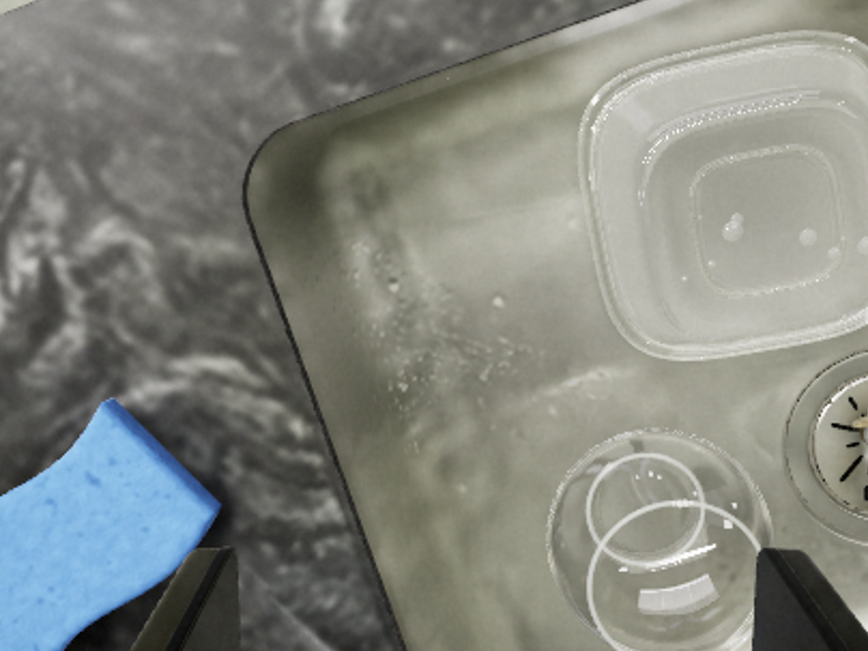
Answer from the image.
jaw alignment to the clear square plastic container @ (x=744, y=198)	right 0.130 meters / up 0.034 meters
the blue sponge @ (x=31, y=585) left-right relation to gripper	left
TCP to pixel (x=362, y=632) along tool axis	0.273 meters
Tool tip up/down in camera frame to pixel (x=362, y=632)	down
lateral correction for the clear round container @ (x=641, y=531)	right
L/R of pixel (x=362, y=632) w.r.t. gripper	left
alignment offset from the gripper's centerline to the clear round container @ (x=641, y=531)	right 0.098 meters / down 0.164 meters
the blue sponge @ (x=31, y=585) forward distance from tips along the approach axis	0.252 meters
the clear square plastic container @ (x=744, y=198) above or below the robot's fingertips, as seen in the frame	above
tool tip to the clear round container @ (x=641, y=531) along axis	0.394 meters
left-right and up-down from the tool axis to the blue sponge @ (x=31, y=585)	left 0.189 meters / down 0.125 meters
